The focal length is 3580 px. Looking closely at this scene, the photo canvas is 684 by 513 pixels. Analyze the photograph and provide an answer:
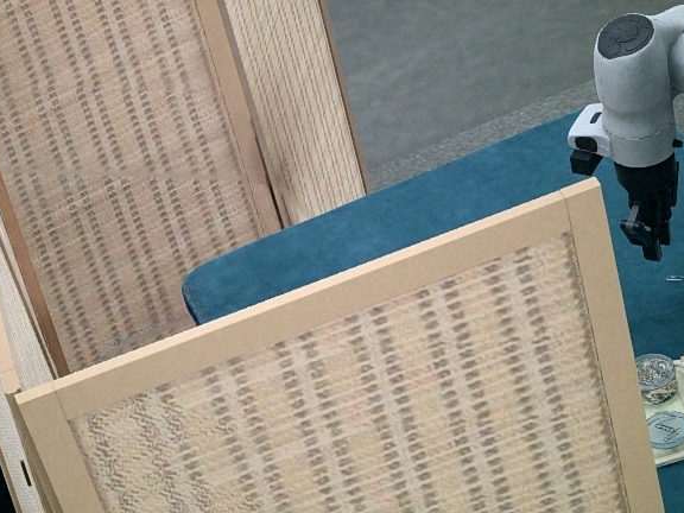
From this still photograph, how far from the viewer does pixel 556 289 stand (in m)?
3.22

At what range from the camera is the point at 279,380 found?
10.433 feet

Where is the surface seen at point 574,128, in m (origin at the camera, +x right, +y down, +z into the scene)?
(0.284, -0.156, 4.381)

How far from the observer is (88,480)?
10.392 feet

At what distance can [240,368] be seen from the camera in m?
3.16

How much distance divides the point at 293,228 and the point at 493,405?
1.63 m

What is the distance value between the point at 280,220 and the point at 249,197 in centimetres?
6.8

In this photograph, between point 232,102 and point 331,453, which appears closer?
point 331,453

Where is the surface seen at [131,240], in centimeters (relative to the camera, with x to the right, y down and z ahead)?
(-29.2, -2.2, 496.1)

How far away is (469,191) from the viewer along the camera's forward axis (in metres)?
4.85

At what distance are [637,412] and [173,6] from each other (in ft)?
5.45

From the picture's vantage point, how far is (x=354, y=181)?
18.240 feet

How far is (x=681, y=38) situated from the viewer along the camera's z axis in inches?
168.92

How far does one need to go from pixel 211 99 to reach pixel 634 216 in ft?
2.57

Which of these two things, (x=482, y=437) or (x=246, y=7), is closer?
(x=482, y=437)

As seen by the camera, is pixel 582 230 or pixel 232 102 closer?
pixel 582 230

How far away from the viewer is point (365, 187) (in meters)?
5.62
